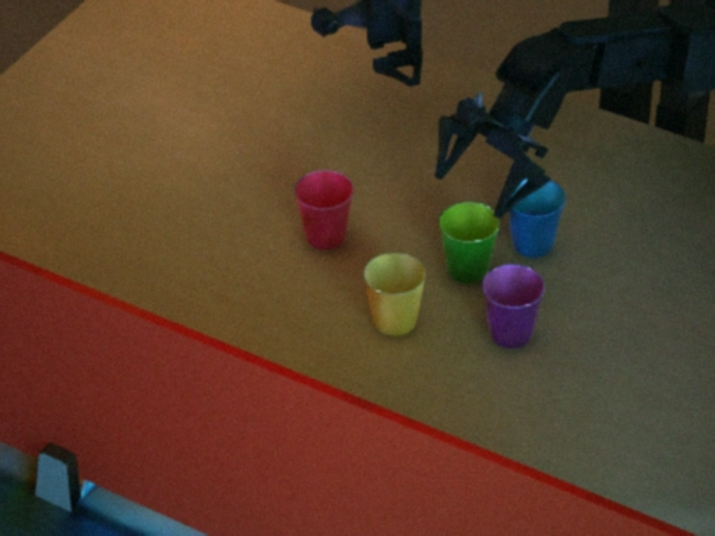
Prompt: how far apart the crimson plastic cup at [323, 193] and the point at [352, 18]
Response: Around 23 cm.

Prompt: What depth would a depth sensor at the camera report for the yellow plastic cup at [401, 289]?
Response: It's 260 cm away.

Prompt: How much distance separates the camera from the point at [306, 203]?
Response: Roughly 270 cm from the viewpoint.

Prompt: What's the camera's distance to the crimson plastic cup at [323, 193]?
Response: Around 271 cm.

Prompt: Estimate the camera's range to the purple plastic cup at [511, 320].
Response: About 251 cm.

